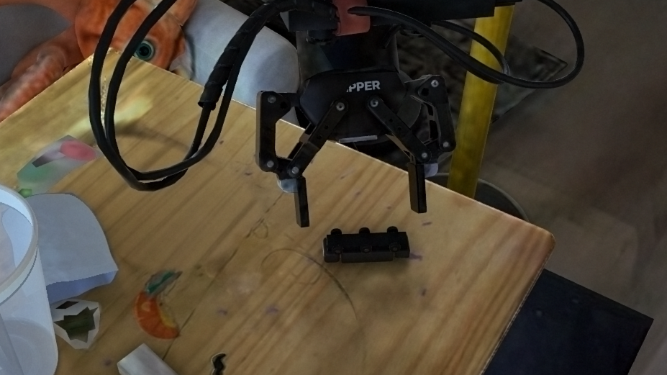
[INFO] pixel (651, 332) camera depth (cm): 182.0
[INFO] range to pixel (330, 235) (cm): 71.4
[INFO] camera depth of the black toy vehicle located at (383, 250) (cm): 71.0
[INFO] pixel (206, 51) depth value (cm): 155.3
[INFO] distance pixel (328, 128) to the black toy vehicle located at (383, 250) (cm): 12.2
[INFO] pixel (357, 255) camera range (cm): 70.9
